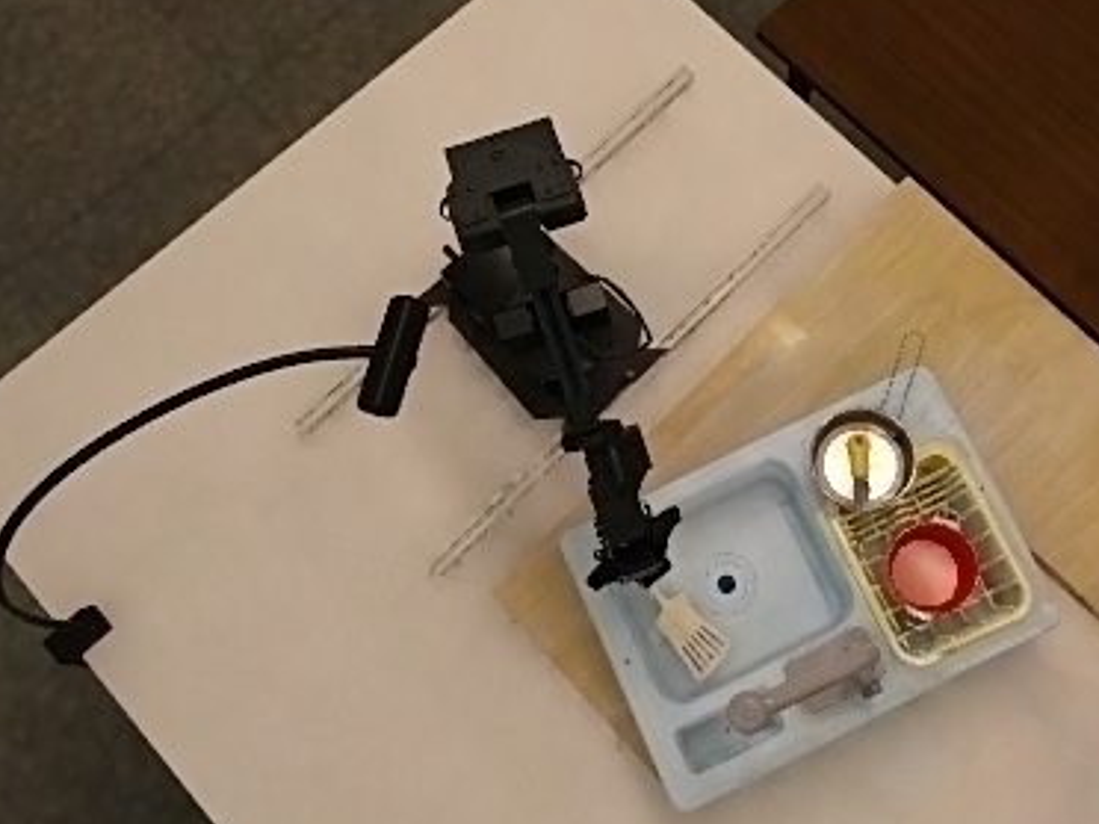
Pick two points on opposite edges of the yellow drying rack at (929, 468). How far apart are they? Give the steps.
Real span ≈ 14.3 cm
Opposite edges: (859, 587), (995, 520)
Span in pixels = √((995 − 859)² + (587 − 520)²) = 152 px
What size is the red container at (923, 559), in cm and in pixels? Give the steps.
Real span ≈ 9.0 cm
Opposite edges: (911, 525), (949, 610)
Span in pixels = √((949 − 911)² + (610 − 525)²) = 93 px
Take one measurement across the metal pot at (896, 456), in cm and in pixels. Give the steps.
Real span ≈ 9.9 cm
Opposite edges: (812, 474), (913, 443)
Span in pixels = √((913 − 812)² + (474 − 443)²) = 106 px
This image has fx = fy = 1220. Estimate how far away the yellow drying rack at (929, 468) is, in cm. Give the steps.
Distance from the camera = focal length × real span / span in pixels = 1220 × 14.3 / 152 = 114.8 cm
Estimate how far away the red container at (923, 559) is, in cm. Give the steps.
Distance from the camera = focal length × real span / span in pixels = 1220 × 9.0 / 93 = 118.1 cm
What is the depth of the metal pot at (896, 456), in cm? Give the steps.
Distance from the camera = focal length × real span / span in pixels = 1220 × 9.9 / 106 = 113.9 cm
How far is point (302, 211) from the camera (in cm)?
134.9
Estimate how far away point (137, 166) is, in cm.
217.3
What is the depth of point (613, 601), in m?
1.12
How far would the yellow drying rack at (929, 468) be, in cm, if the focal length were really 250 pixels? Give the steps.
Distance from the camera = focal length × real span / span in pixels = 250 × 14.3 / 152 = 23.5 cm
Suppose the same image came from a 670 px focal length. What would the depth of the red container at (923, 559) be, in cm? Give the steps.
Distance from the camera = focal length × real span / span in pixels = 670 × 9.0 / 93 = 64.8 cm
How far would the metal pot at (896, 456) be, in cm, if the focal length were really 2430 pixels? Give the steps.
Distance from the camera = focal length × real span / span in pixels = 2430 × 9.9 / 106 = 227.0 cm
